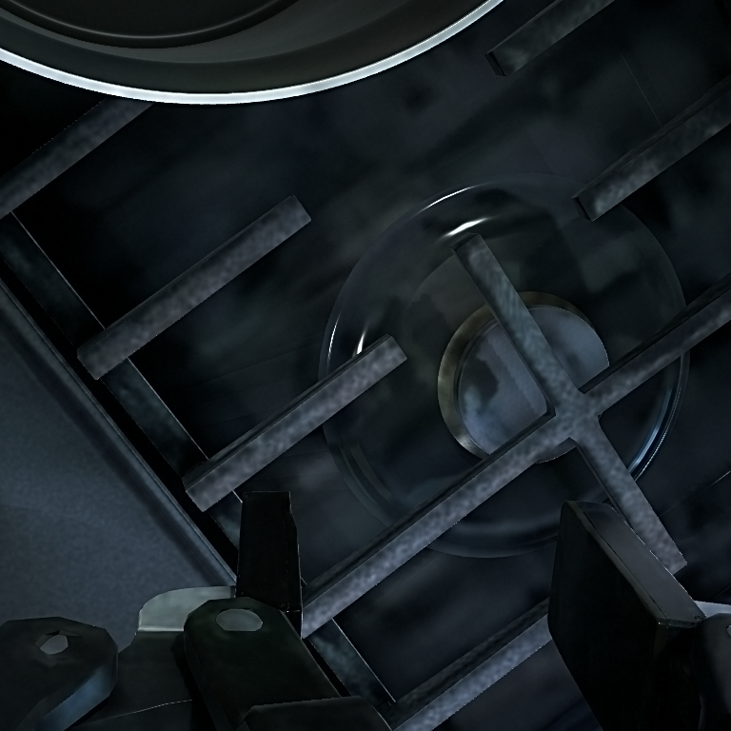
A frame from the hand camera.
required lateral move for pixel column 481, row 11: right
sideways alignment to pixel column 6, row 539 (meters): left by 0.100
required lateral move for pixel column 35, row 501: left
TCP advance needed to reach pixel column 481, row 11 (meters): 0.072
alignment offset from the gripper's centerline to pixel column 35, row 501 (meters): left by 0.090, down by 0.069
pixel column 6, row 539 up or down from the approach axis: down
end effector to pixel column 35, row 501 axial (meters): 0.183
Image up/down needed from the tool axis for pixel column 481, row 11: up
